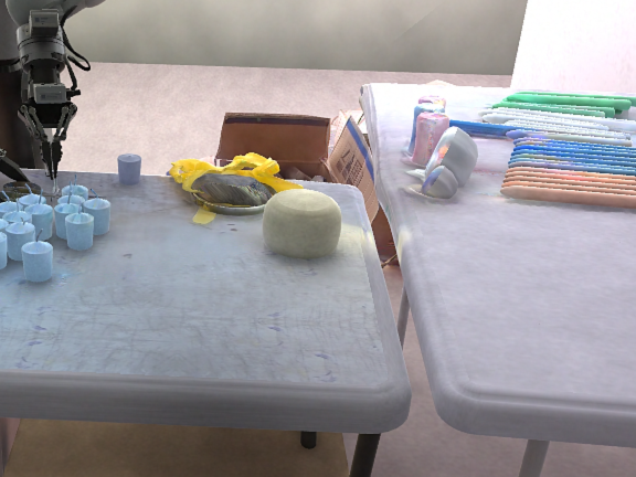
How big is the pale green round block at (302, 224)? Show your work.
Real span: about 10.6 cm
Edge pixels: (262, 221), (341, 227)
Span in the image = sqrt((341 - 262)^2 + (227 - 221)^2) = 79 px
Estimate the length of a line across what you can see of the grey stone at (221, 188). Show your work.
Real span: about 12.3 cm
Edge pixels: (191, 187), (270, 192)
Span in the image = sqrt((270 - 191)^2 + (192 - 187)^2) = 79 px
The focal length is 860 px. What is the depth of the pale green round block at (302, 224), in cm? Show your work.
Depth = focal length * real span / span in the image = 860 * 10.6 / 79 = 115.4 cm
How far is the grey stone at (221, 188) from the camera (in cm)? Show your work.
Depth = focal length * real span / span in the image = 860 * 12.3 / 79 = 133.9 cm
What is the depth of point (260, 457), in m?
1.266
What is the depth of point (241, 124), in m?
1.830
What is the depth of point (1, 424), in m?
1.622
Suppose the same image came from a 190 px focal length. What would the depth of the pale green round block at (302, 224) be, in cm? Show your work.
Depth = focal length * real span / span in the image = 190 * 10.6 / 79 = 25.5 cm
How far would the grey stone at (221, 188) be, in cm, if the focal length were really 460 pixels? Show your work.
Depth = focal length * real span / span in the image = 460 * 12.3 / 79 = 71.6 cm
